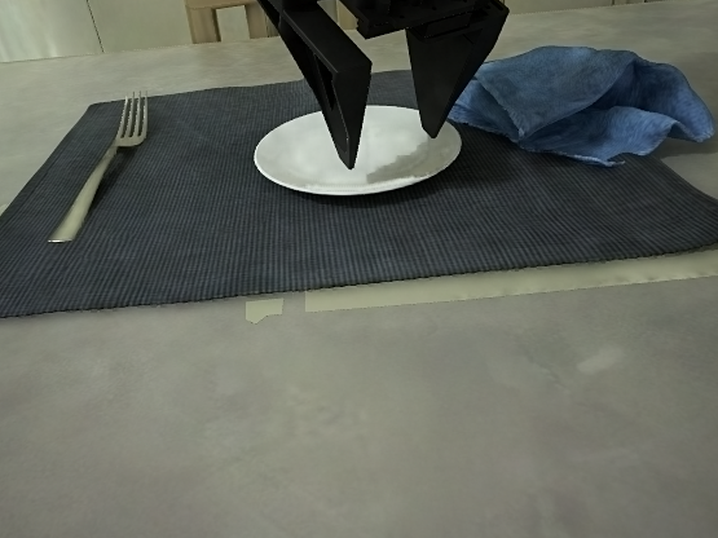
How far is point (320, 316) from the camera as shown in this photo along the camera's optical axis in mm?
272

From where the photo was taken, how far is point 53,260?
32.2cm

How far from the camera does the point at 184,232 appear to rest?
33.9 centimetres

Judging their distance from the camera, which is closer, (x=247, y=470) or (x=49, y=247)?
(x=247, y=470)

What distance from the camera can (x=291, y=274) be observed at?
0.296 meters

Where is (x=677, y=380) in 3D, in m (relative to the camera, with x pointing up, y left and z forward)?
(-0.043, -0.122, 0.227)

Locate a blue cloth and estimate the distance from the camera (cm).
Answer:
[577,98], 37.6 cm

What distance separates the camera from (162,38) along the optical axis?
184.4 centimetres

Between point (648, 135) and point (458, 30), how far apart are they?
0.150 metres

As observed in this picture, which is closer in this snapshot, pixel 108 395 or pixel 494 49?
pixel 108 395

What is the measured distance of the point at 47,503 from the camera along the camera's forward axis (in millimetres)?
200

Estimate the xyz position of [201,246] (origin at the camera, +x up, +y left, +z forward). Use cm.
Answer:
(1.3, 8.9, 32.5)

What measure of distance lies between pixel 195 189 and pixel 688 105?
317 mm

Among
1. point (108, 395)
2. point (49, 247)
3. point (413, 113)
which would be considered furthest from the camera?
point (413, 113)

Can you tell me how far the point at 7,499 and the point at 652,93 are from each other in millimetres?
411

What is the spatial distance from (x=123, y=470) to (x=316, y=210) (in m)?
0.187

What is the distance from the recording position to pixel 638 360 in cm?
23.7

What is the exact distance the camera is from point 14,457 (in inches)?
8.53

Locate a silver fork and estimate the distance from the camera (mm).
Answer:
[66,233], 343 mm
